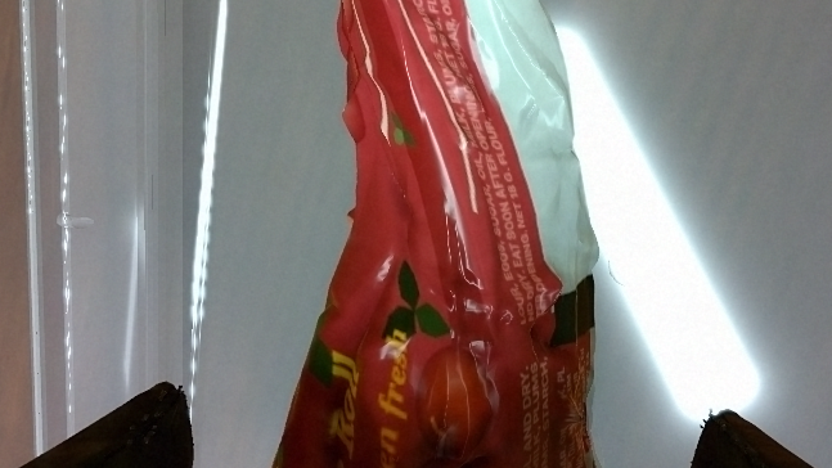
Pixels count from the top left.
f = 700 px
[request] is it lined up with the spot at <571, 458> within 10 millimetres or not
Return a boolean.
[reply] False
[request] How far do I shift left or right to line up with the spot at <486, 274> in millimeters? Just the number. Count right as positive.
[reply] +6
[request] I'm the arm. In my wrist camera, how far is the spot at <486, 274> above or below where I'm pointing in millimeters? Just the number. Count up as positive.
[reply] +22
